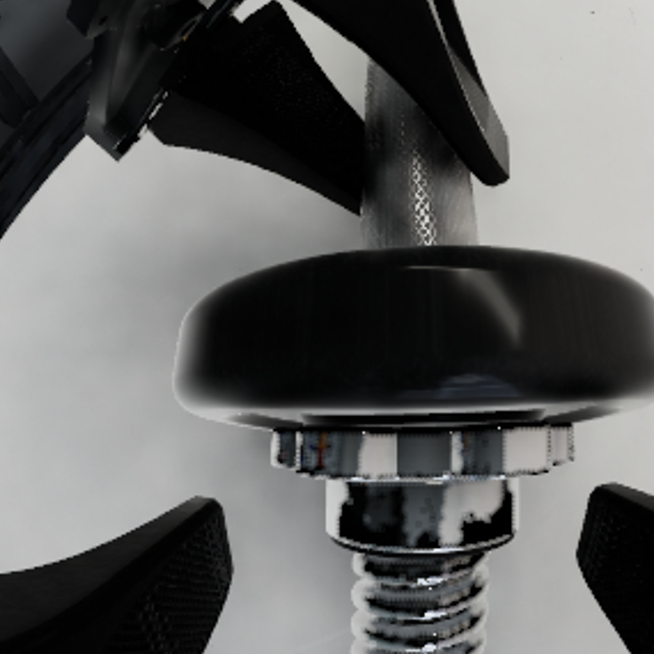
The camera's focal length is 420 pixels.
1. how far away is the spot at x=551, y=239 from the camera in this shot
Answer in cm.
That's 13.7cm.
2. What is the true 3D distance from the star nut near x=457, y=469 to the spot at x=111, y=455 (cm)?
I'd say 13.0cm.
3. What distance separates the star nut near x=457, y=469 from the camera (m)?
0.054m or so.
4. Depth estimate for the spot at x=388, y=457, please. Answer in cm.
That's 5.6cm.
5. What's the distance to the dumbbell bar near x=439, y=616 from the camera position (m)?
Looks like 0.060m.
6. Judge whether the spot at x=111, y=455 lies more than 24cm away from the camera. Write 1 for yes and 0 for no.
0
